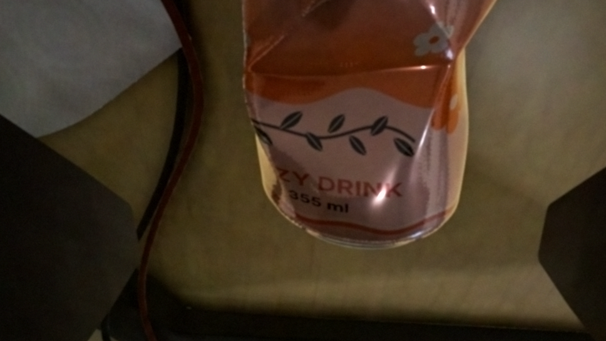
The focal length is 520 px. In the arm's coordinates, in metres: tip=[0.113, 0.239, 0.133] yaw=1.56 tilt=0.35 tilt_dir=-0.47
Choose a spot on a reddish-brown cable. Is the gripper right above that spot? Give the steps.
Reddish-brown cable: at (169, 4)
Spot straight below the gripper: (365, 97)
Error right in the picture ≈ -0.071 m
Error up in the picture ≈ -0.002 m
Picture right, in the arm's axes = (cos(yaw), sin(yaw)) = (cos(1.56), sin(1.56)) = (0.011, 1.000)
Picture up, in the arm's axes = (-sin(yaw), cos(yaw)) = (-1.000, 0.011)
Move = error right * picture right + error up * picture up = -0.071 * (0.011, 1.000) + (-0.002) * (-1.000, 0.011) = (0.001, -0.071) m
Goal = tip + move = (0.113, 0.239) + (0.001, -0.071) = (0.114, 0.168) m
Distance to move = sqrt(0.001^2 + (-0.071)^2) = 0.071 m
Lined up (within 0.02 m)? 0.071 >= 0.02, so no
